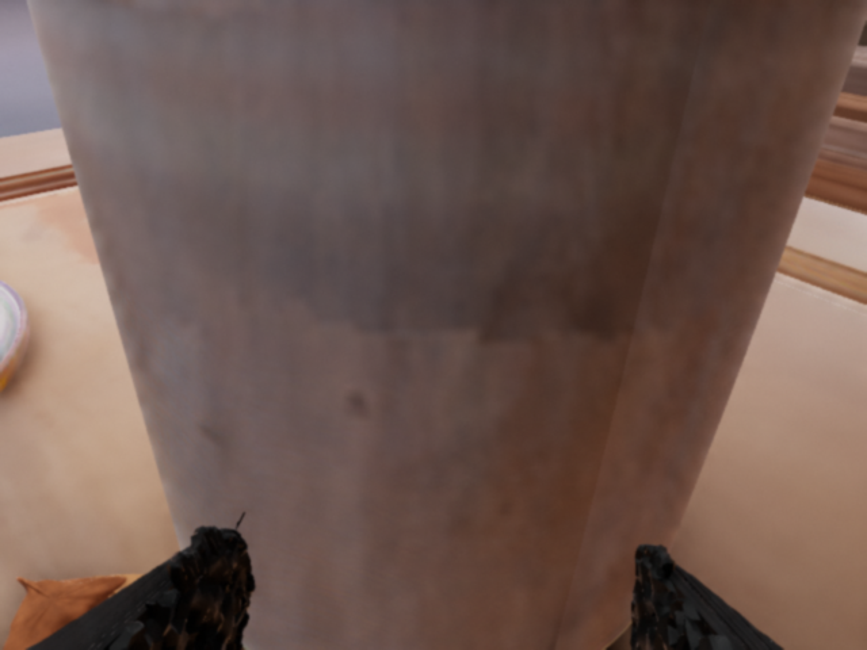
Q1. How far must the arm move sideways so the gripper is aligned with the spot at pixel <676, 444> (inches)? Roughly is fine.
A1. 2 inches right or so.

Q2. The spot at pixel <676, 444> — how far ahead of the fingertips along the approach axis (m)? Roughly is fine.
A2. 0.05 meters along the approach axis.

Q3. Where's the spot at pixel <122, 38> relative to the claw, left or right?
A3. Should be left.

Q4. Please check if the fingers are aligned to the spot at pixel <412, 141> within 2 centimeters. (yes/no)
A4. no

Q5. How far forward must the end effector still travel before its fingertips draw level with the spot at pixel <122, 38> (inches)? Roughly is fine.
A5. Looks like 1 inch.

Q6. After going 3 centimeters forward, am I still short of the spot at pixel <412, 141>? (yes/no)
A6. no

